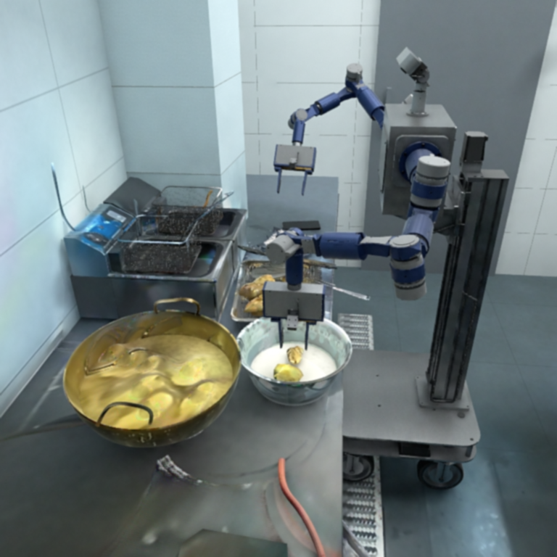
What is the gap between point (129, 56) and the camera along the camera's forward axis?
1749mm

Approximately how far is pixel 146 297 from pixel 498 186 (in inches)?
44.24

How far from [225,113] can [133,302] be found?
0.78 m

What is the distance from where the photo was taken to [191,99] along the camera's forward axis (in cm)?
179.6

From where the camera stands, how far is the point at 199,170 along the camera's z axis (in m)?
1.92

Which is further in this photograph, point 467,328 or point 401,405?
point 401,405

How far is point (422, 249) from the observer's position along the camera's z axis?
1.12 metres

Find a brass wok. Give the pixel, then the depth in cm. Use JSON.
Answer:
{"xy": [130, 384], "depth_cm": 116.3}

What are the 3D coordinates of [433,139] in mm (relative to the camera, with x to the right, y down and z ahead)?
(418, -375, 1412)

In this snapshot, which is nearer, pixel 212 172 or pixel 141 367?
pixel 141 367

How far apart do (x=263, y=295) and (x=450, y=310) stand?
0.81 metres

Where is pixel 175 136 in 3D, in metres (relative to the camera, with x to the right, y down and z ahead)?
(-0.369, -0.507, 1.870)

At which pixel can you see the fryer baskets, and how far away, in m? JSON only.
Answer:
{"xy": [169, 264], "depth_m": 1.615}

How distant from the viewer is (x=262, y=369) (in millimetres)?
1388

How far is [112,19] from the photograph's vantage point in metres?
1.70

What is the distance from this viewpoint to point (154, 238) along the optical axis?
1.77 meters

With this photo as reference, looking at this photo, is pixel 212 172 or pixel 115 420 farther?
pixel 212 172

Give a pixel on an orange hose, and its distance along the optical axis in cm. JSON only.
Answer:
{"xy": [321, 551], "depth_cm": 97.3}

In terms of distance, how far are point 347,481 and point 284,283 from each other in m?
1.20

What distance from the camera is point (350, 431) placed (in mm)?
1924
